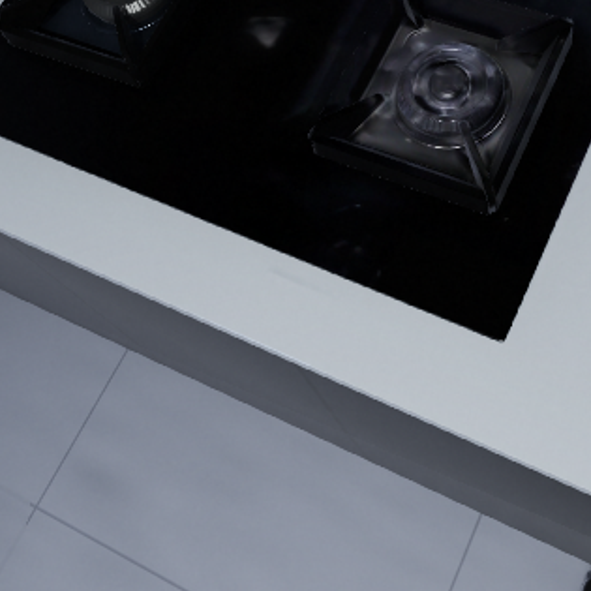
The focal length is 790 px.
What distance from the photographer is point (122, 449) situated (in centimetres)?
165.9

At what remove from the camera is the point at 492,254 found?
0.782 metres

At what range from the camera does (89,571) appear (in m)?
1.595

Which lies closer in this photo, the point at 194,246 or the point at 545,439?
the point at 545,439

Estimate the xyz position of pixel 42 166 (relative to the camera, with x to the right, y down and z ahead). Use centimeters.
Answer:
(-29.3, -15.4, 96.3)

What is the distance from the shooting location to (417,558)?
1448mm

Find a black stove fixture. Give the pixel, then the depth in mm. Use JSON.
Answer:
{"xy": [535, 38], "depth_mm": 807}

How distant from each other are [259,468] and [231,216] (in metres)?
0.821

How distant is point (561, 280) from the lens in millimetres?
764

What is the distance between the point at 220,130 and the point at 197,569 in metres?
0.946

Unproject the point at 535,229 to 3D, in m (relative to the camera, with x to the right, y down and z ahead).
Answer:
(0.245, -0.067, 0.779)

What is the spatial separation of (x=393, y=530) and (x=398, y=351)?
0.791 metres

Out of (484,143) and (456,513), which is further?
(456,513)

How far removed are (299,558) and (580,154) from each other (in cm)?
99.1

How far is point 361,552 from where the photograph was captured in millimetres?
1477

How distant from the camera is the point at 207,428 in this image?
1.629 metres

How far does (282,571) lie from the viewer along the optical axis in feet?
4.929
